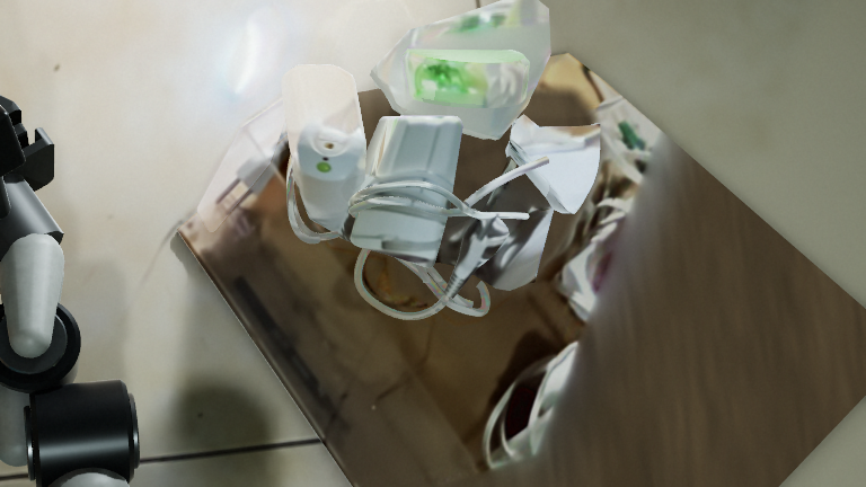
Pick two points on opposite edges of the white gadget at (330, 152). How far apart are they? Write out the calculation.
True span ≈ 5.5 cm
Edge pixels: (291, 154), (366, 151)
Apparent span = √((366 - 291)² + (154 - 151)²) = 75 px
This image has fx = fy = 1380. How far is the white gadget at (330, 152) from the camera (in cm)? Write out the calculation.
Depth = focal length × true span / apparent span = 1380 × 5.5 / 75 = 101.2 cm
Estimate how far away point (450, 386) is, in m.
1.094
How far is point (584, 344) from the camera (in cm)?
112.9
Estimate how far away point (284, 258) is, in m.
1.070
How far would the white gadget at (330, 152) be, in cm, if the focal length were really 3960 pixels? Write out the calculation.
Depth = focal length × true span / apparent span = 3960 × 5.5 / 75 = 290.4 cm
